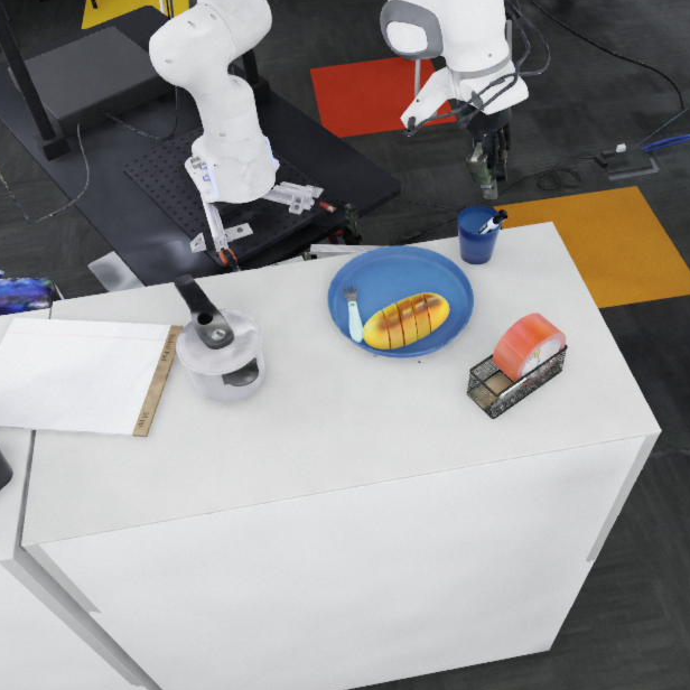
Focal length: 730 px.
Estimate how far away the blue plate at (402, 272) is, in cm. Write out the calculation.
Physical size: about 24.7 cm
Edge pixels: (327, 301), (473, 301)
Size in pixels = 473 - 327 = 146 px
Distance from the camera = focal length * physical size / size in pixels = 730 * 24.7 / 146 = 123.5 cm
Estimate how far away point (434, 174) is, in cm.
310.8
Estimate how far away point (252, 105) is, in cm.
141.3
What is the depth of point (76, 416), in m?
1.13
